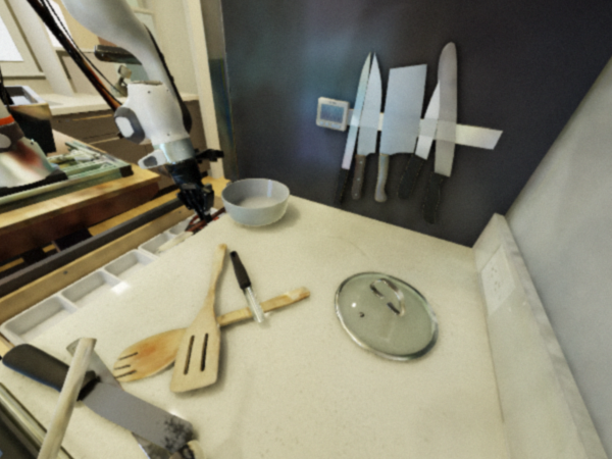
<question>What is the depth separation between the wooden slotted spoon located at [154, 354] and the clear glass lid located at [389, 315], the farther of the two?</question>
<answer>6.2 cm</answer>
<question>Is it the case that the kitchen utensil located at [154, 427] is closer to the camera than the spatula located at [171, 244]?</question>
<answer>yes</answer>
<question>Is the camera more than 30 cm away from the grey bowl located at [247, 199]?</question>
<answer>yes</answer>
